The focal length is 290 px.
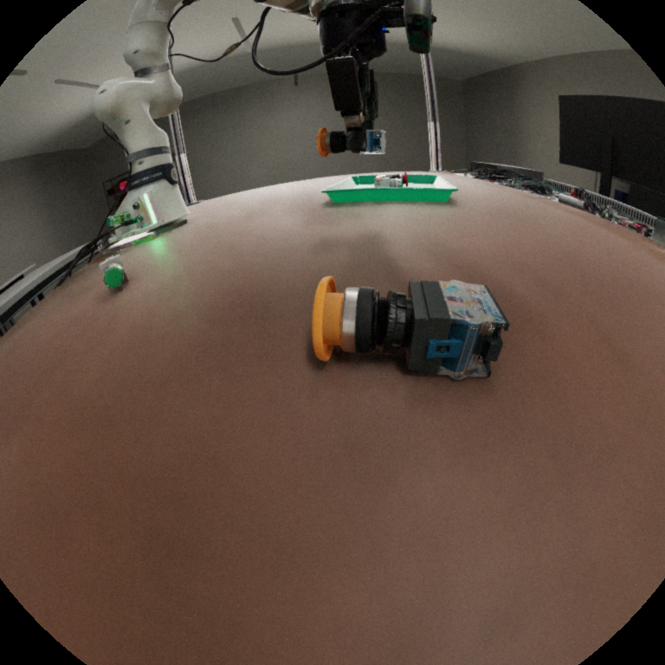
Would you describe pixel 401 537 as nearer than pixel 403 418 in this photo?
Yes

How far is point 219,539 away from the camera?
68 mm

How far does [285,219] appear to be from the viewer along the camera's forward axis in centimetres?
42.3

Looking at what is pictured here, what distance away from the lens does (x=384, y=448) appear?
94 mm

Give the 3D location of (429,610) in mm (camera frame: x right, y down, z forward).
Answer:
(25, 73, 46)

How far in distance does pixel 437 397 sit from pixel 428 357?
1.7cm

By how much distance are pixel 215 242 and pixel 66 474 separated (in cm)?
34.7

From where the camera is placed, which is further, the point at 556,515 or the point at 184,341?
the point at 184,341

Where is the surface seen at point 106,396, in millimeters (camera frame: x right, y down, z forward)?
(-132, 37, 127)

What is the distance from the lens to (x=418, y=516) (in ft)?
0.233

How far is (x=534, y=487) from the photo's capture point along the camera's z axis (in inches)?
2.69

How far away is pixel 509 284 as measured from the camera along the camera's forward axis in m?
0.181

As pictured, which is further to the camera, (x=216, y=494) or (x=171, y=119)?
(x=171, y=119)

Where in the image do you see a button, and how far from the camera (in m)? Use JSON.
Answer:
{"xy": [337, 142], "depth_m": 0.277}

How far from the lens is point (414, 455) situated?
89mm

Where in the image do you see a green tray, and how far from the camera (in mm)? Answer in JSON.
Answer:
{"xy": [354, 193], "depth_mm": 471}

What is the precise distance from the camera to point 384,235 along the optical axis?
293mm

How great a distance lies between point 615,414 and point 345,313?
0.440 ft

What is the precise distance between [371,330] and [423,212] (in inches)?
13.41
